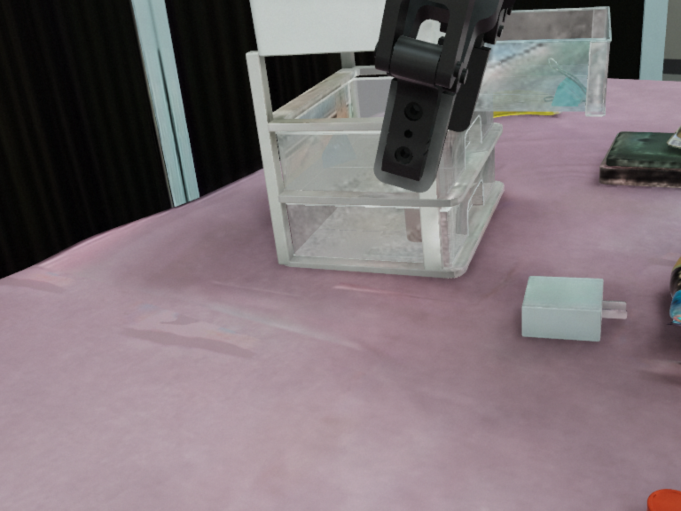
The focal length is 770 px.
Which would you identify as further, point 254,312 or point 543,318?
point 254,312

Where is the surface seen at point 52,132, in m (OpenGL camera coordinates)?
(-0.386, 0.165, -1.025)

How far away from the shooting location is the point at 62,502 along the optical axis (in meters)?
0.42

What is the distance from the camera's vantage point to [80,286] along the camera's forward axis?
2.219 ft

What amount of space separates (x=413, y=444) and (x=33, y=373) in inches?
11.27

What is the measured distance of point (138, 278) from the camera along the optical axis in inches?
26.77

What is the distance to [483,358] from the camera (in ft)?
1.67

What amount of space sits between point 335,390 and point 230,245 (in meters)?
0.27

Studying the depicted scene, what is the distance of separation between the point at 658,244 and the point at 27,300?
0.54 meters

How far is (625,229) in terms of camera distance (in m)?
0.68

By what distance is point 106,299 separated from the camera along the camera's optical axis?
647 mm

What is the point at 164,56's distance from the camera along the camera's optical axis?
3.623 feet

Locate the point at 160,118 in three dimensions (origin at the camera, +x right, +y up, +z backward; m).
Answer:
(-0.266, 0.202, -1.127)

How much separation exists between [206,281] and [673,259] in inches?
15.16

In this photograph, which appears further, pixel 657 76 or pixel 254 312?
pixel 657 76

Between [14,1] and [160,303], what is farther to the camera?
[14,1]

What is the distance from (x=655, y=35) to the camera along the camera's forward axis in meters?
1.48
